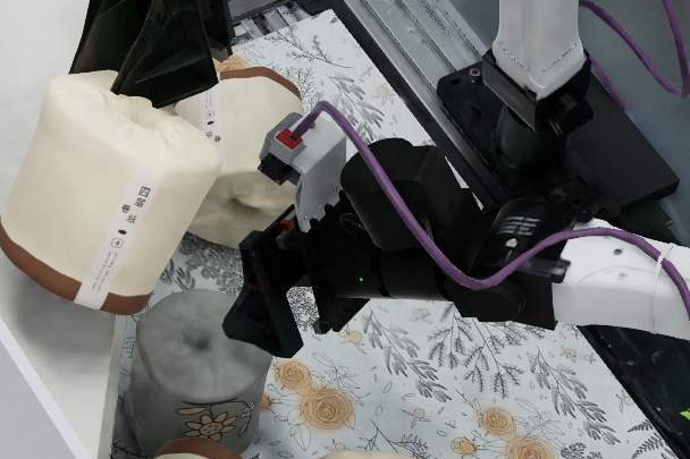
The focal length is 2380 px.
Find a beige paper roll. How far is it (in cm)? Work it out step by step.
Pixel: (64, 228)
Edge pixels: (45, 289), (149, 99)
Size in pixels = sqrt((149 - 45)^2 + (289 - 99)^2) = 217 px
Physical size: about 13.9 cm
Depth = focal length * physical size / size in pixels = 2380 * 13.9 / 217 = 152.5 cm
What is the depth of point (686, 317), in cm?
161.3
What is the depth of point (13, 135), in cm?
167.0
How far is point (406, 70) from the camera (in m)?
2.176
